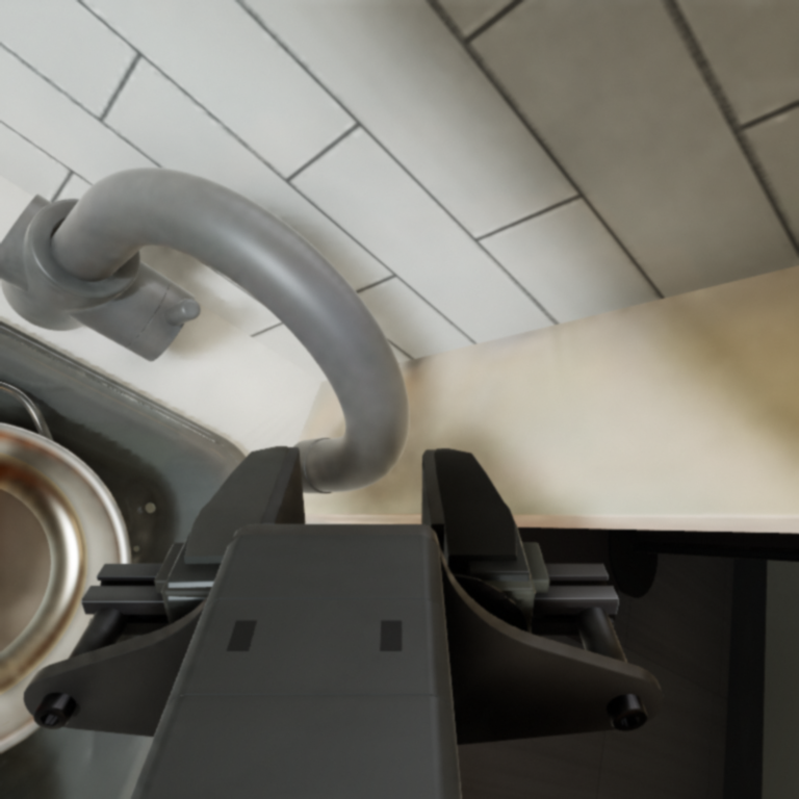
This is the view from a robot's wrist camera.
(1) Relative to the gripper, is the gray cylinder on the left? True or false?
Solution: True
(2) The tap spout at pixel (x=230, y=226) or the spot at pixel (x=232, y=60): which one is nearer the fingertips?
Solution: The tap spout
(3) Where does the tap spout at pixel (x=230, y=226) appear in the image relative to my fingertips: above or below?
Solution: Above
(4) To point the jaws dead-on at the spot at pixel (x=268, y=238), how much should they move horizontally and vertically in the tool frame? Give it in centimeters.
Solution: Left by 2.2 centimeters, then up by 5.7 centimeters
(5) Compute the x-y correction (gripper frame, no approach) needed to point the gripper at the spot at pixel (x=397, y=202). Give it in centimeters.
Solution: Right by 0.9 centimeters, then up by 6.0 centimeters
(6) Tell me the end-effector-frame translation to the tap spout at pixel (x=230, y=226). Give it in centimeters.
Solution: Left by 3.1 centimeters, then up by 6.0 centimeters, then forward by 1.9 centimeters
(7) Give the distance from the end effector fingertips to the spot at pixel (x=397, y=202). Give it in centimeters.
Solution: Roughly 8.4 centimeters
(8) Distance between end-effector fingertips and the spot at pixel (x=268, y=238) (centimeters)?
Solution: Roughly 6.4 centimeters
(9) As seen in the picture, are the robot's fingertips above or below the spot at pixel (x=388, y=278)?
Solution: Below
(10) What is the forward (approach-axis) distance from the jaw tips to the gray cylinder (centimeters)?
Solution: Roughly 7.8 centimeters
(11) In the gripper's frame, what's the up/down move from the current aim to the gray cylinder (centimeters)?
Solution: Up by 1.8 centimeters
